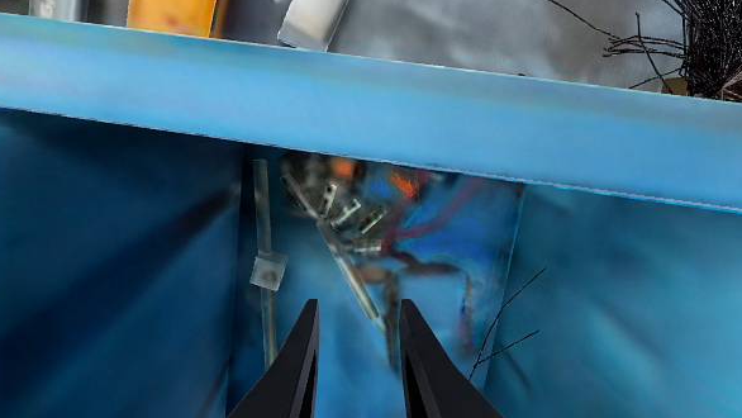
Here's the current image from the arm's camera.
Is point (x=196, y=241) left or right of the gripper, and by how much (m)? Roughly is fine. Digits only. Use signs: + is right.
-0.05
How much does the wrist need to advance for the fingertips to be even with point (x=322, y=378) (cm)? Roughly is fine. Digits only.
1
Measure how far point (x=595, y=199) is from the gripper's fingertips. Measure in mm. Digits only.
79
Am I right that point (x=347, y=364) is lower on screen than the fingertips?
yes
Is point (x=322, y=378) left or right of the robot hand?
left
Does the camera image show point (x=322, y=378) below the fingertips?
yes
